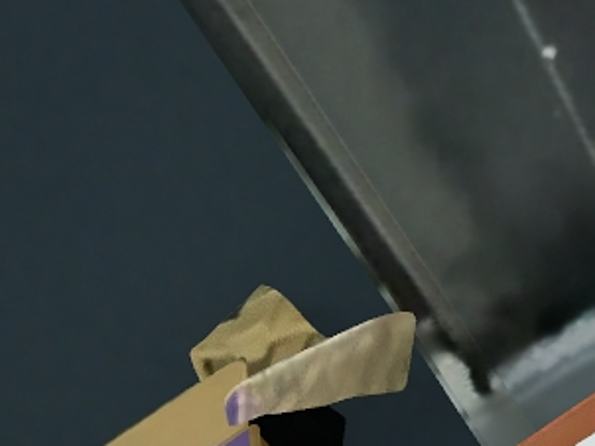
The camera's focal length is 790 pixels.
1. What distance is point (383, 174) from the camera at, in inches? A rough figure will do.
The depth is 12 in.
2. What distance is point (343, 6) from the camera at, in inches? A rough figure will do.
The depth is 11 in.
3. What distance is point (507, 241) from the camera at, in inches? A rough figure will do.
The depth is 12 in.
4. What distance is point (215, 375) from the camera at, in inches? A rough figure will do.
The depth is 15 in.
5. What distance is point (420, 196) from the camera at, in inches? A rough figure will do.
The depth is 12 in.
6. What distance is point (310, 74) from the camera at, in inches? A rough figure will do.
The depth is 11 in.
